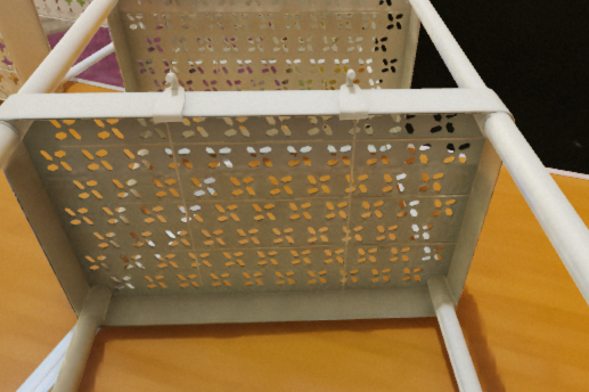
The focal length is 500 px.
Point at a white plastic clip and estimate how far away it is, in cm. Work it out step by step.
Pixel: (354, 99)
Endpoints: (350, 69), (354, 119)
Apparent size = sqrt((354 - 350)^2 + (119 - 69)^2) = 50 px
Physical size: about 3.1 cm
Depth = focal length * physical size / apparent size = 500 * 3.1 / 50 = 31.0 cm
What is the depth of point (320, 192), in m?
0.370
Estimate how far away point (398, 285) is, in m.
0.446
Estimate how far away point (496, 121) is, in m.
0.294
